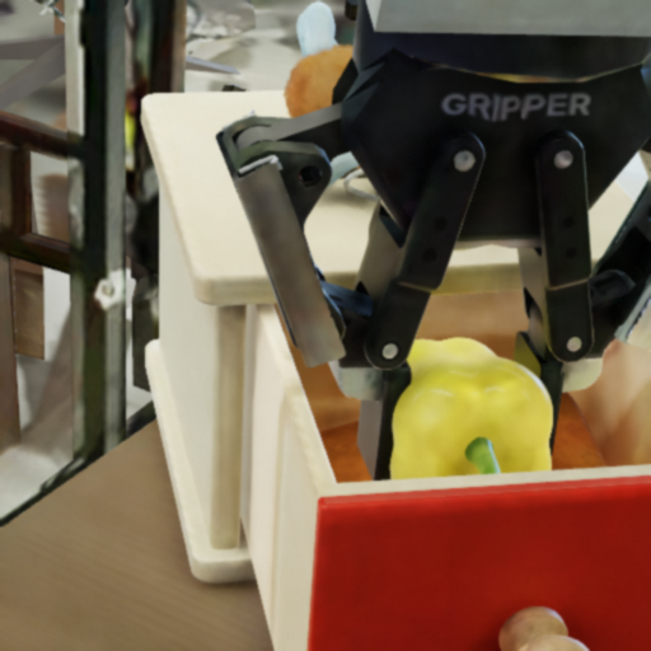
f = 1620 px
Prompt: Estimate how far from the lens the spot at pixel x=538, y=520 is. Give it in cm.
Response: Around 40.0 cm.

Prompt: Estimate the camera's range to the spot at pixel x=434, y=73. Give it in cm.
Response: Close to 39.2 cm.

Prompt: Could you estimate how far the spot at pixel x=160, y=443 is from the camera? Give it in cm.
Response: Roughly 58.7 cm.

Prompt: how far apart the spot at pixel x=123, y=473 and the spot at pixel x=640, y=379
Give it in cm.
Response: Around 19.2 cm.

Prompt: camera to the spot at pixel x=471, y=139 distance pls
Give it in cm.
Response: 39.7 cm from the camera.

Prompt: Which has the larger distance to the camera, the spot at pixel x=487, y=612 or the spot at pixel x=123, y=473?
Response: It's the spot at pixel x=123, y=473.

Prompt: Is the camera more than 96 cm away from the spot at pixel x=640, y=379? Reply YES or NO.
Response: NO

